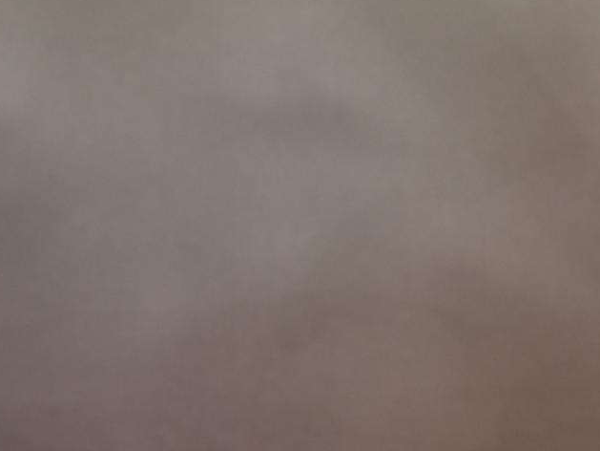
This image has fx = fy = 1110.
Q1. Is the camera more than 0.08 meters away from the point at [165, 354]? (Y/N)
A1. Y

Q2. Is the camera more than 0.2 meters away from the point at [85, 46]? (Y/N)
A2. N

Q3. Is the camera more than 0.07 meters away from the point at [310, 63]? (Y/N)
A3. Y

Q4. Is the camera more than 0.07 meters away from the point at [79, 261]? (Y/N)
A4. Y

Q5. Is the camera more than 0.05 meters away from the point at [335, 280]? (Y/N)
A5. Y

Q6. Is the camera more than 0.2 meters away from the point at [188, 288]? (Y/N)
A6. N

